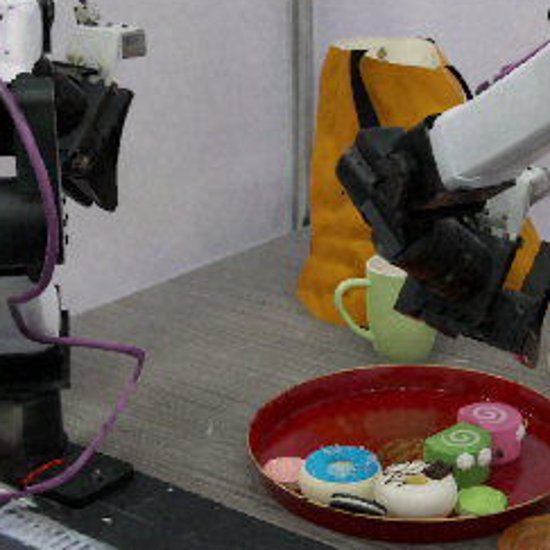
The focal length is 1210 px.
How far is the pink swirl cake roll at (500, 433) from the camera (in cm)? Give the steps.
Physical span ≈ 6.3 cm
Edge pixels: (478, 403), (518, 457)
Apparent span = √((518 - 478)² + (457 - 403)²) = 67 px
Depth = focal length × physical span / apparent span = 1210 × 6.3 / 67 = 113.8 cm
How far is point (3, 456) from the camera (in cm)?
103.7
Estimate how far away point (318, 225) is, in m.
1.465
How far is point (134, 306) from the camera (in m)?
1.447
